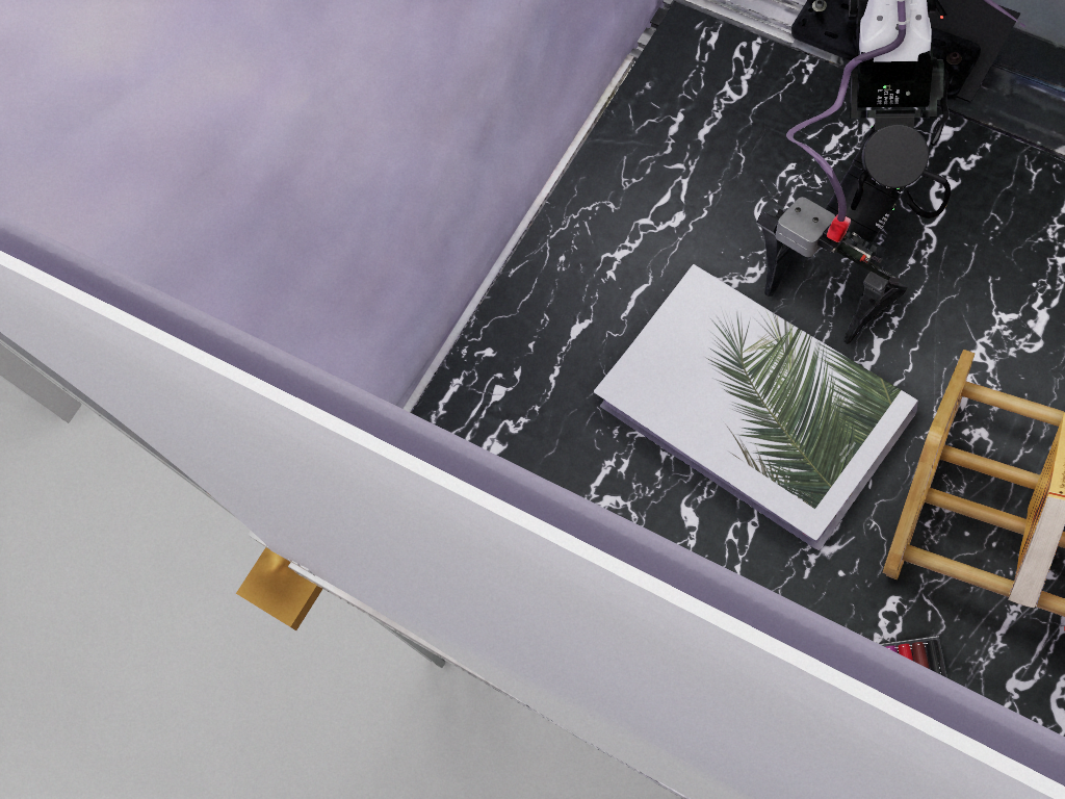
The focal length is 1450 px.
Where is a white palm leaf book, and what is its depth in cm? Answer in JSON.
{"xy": [705, 367], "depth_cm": 147.4}
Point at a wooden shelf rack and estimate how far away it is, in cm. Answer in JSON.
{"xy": [950, 407], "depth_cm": 123.8}
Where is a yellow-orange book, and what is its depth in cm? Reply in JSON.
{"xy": [1046, 499], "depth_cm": 120.0}
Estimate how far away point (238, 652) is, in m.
2.300
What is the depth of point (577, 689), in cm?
112.3
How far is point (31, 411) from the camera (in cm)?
251.9
